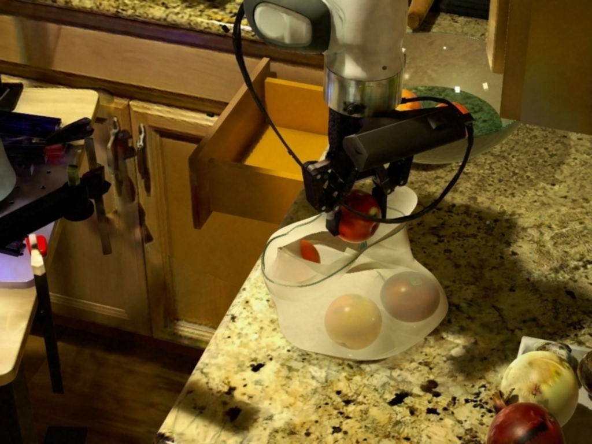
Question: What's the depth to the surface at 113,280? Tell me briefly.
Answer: 2.77 m from the camera.

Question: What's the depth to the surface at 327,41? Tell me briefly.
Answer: 1.45 m from the camera.

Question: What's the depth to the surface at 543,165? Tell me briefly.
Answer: 1.92 m from the camera.

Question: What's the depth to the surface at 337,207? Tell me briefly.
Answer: 1.58 m from the camera.

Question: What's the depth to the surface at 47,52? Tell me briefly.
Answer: 2.46 m from the camera.

